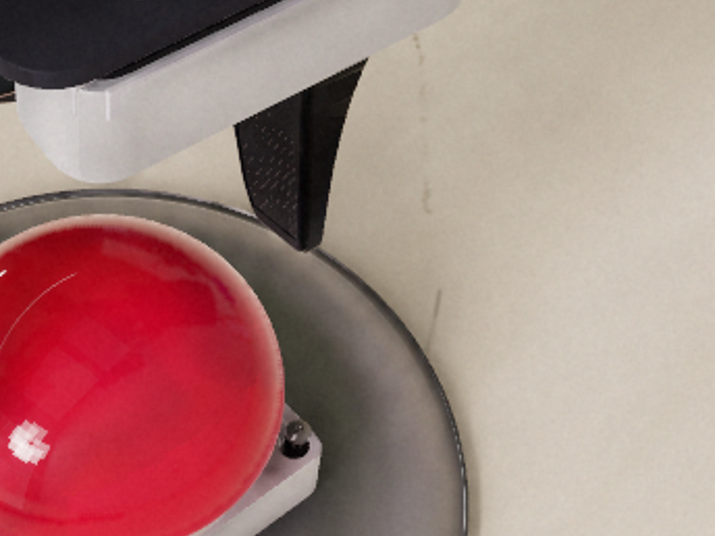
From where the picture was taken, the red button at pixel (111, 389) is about 13.9 inches away.
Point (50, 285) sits 14.3 inches from the camera.
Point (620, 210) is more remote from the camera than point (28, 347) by 6.2 inches.
